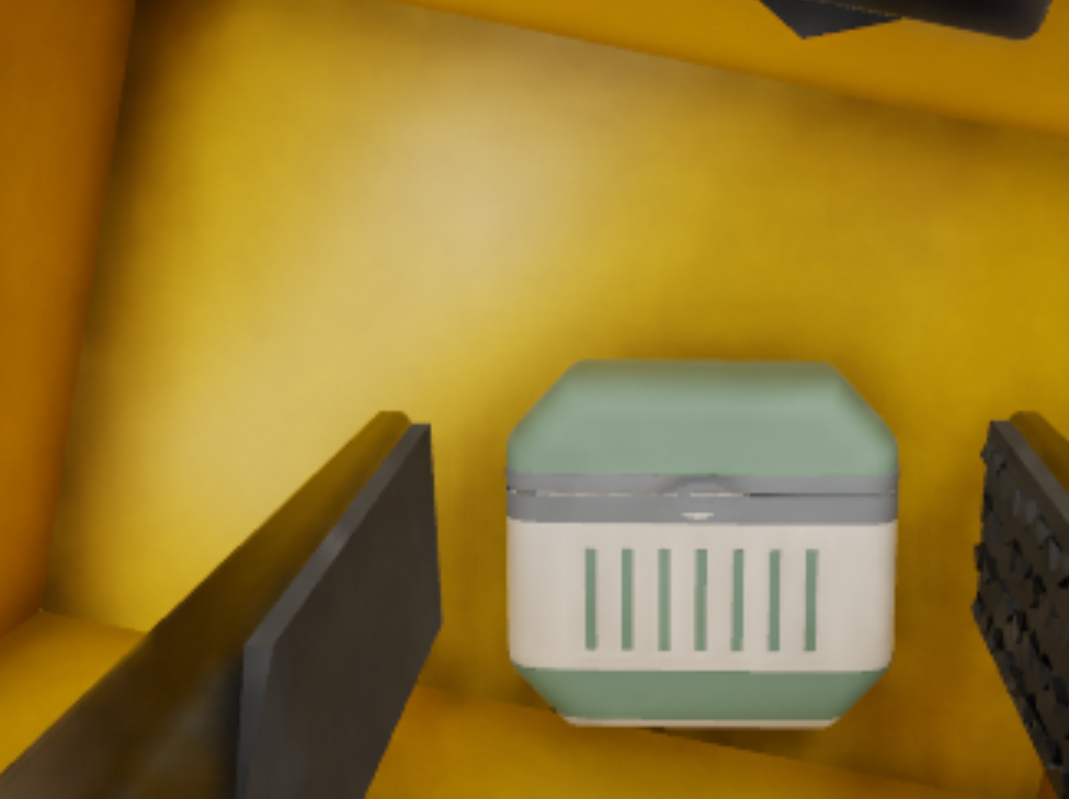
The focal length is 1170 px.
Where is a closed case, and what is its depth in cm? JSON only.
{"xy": [639, 491], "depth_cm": 13.4}
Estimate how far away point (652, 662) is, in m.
0.14
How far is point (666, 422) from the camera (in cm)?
13.3
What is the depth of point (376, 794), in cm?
13.1
